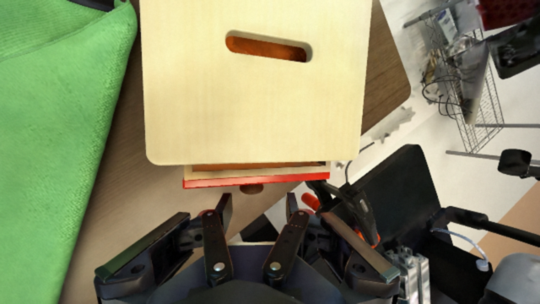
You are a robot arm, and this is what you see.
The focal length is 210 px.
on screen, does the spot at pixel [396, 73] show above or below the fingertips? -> above
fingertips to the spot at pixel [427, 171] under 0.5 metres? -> yes
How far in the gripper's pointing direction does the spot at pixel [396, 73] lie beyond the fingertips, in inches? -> 5.6 inches
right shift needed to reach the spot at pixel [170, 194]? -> no
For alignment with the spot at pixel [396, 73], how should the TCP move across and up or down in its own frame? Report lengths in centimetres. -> right: 19.7 centimetres, then up: 13.3 centimetres
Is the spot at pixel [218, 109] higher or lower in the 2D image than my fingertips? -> higher
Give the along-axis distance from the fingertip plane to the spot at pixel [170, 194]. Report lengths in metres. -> 0.030 metres
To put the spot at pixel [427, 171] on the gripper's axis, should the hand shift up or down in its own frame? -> down
